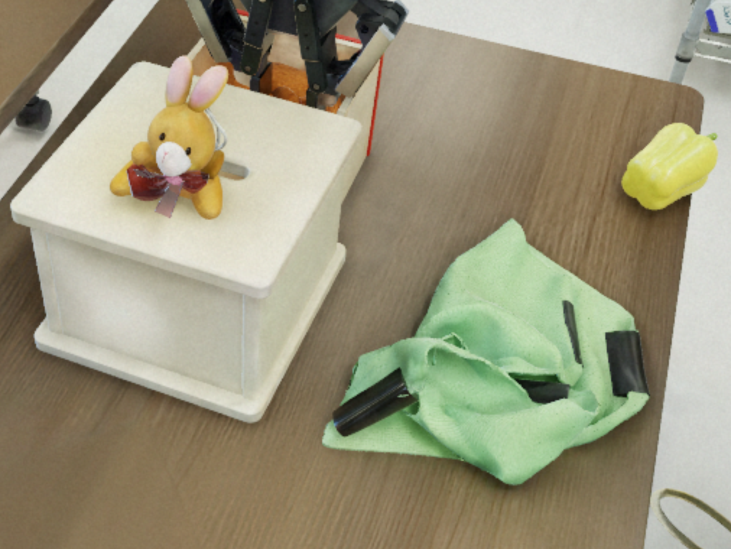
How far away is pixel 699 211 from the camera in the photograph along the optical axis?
6.088 ft

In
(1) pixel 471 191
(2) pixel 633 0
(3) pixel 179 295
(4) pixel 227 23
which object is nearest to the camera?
(3) pixel 179 295

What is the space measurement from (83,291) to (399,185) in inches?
10.14

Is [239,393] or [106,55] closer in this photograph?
[239,393]

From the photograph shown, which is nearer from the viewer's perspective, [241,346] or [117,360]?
[241,346]

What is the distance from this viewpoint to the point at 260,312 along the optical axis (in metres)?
0.571

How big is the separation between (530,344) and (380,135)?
0.238 metres

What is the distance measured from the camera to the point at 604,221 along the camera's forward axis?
76.5 centimetres

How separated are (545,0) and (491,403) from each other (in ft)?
5.928

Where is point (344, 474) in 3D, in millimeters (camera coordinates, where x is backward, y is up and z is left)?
(-604, -111, 12)

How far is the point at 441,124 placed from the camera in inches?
32.47

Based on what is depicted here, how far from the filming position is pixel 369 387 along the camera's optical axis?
62.3cm

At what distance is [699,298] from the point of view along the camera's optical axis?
171.2cm

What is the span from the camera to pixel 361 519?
0.585 m

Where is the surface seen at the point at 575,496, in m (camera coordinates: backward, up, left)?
(-0.607, -0.123, -0.116)

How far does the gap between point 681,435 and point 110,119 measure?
1115 mm

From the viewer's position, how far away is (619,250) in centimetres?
74.6
